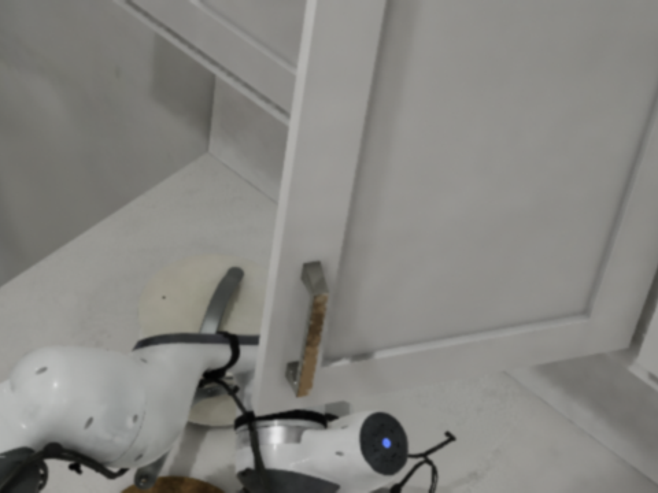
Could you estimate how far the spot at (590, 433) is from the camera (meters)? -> 2.42m
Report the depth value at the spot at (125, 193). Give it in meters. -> 2.94m
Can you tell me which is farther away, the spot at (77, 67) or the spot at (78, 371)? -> The spot at (77, 67)
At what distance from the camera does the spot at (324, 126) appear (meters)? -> 1.45m
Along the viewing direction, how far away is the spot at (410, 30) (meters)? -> 1.42m
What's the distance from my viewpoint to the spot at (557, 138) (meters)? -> 1.56m
